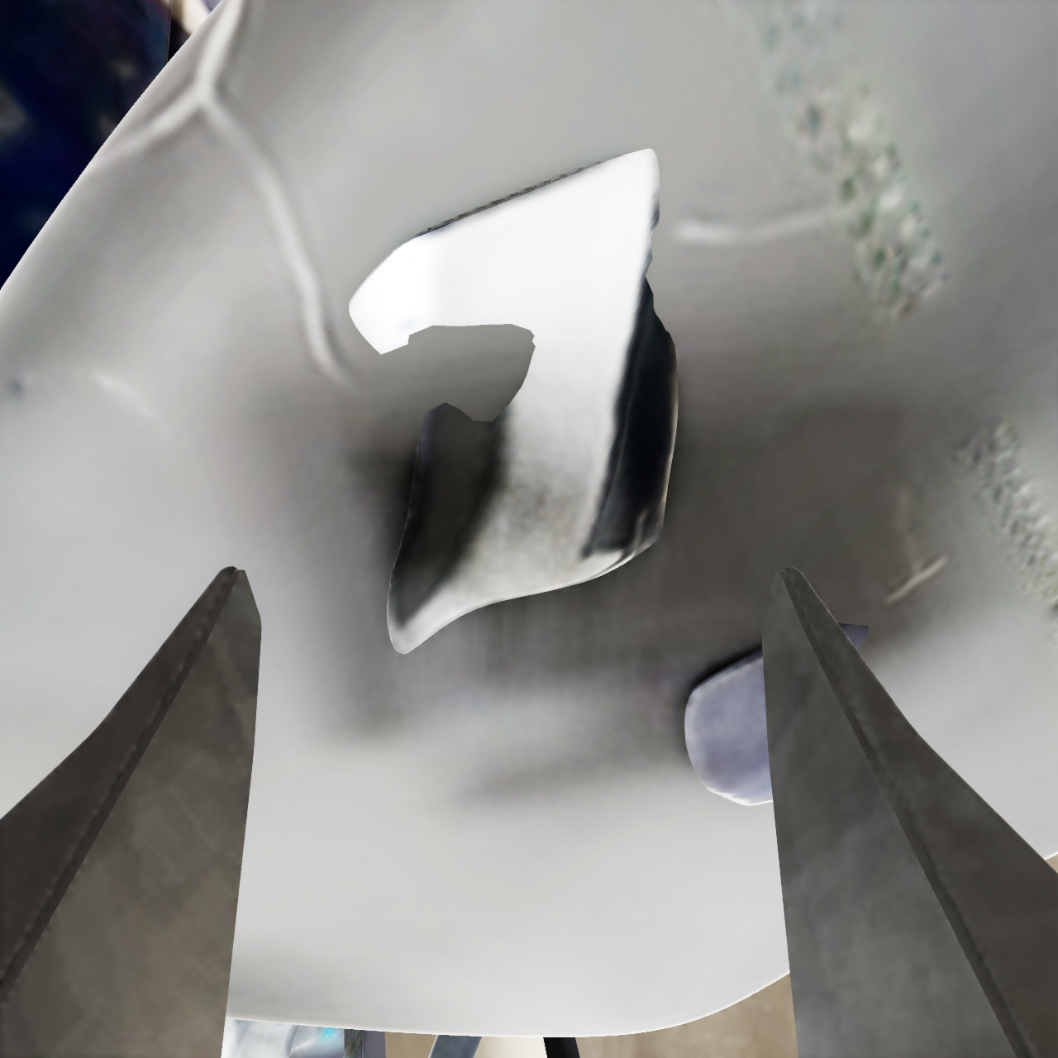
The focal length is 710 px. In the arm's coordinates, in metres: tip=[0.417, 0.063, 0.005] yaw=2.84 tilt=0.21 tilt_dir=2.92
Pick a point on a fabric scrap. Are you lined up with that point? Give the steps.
Fabric scrap: at (570, 483)
Going straight down, the gripper lands at: (476, 471)
Error right in the picture ≈ 0.015 m
Error up in the picture ≈ 0.002 m
Picture right, in the arm's axes = (cos(yaw), sin(yaw)) = (cos(2.84), sin(2.84)) = (-0.955, 0.297)
Picture up, in the arm's axes = (-sin(yaw), cos(yaw)) = (-0.297, -0.955)
Move = error right · picture right + error up · picture up = 0.015 · (-0.955, 0.297) + 0.002 · (-0.297, -0.955) = (-0.015, 0.003) m
Goal = tip + move = (0.417, 0.063) + (-0.015, 0.003) = (0.402, 0.066) m
Length of the move = √((-0.015)² + 0.003²) = 0.015 m
Lined up (within 0.02 m)? 0.015 < 0.02, so yes
